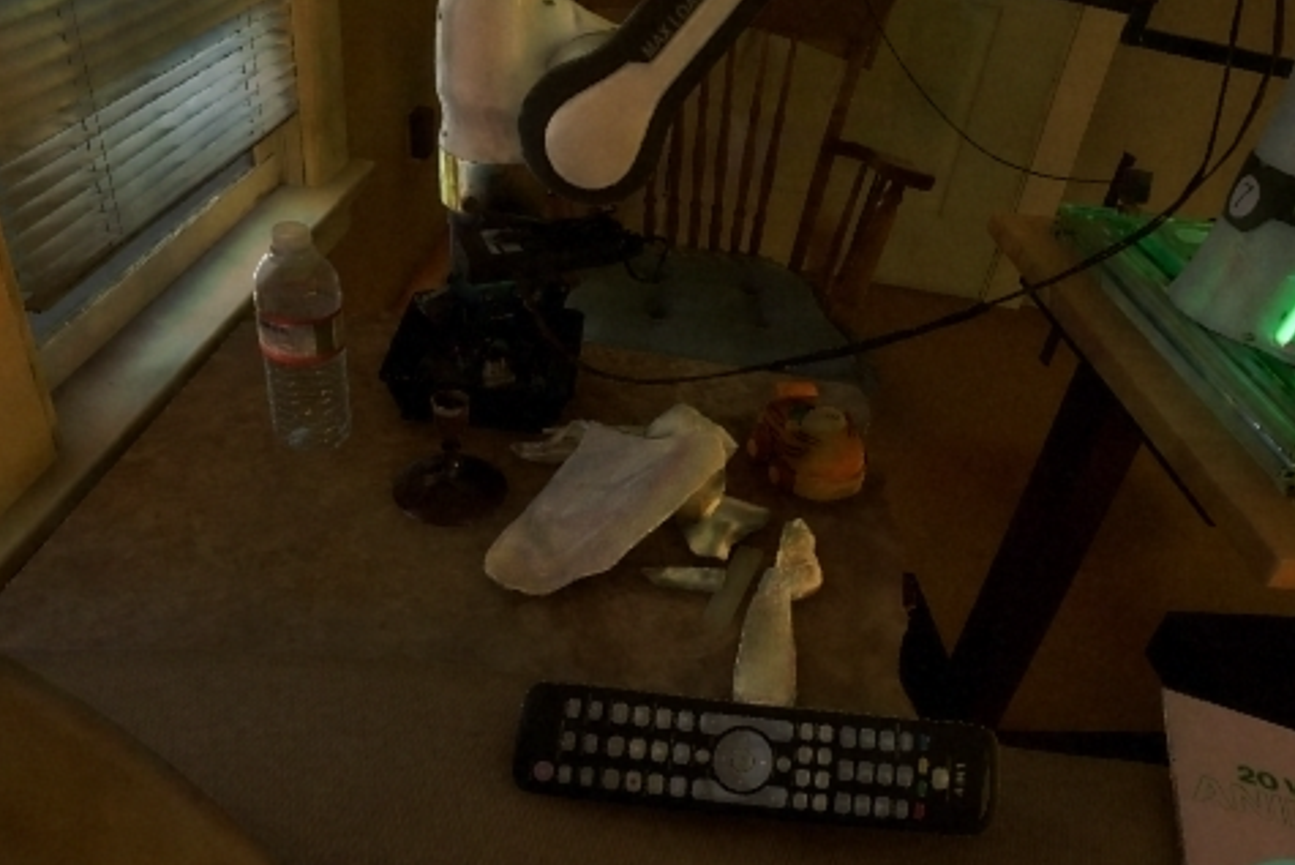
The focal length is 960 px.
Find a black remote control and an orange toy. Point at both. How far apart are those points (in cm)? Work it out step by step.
Black remote control: pixel (898, 762), depth ≈ 42.3 cm
Orange toy: pixel (827, 440), depth ≈ 86.5 cm
Offset in the image plane ≈ 15.2 cm
Depth offset = 86.5 − 42.3 = 44.2 cm
Total distance = √(offset in the image plane² + depth offset²) = √(15.2² + 44.2²) = 46.7 cm
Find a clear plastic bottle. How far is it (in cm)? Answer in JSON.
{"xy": [306, 399], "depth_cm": 77.8}
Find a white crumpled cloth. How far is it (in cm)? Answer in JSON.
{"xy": [560, 547], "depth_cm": 74.9}
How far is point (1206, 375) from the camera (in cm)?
84.3
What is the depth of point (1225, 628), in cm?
140.7
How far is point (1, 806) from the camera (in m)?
0.26
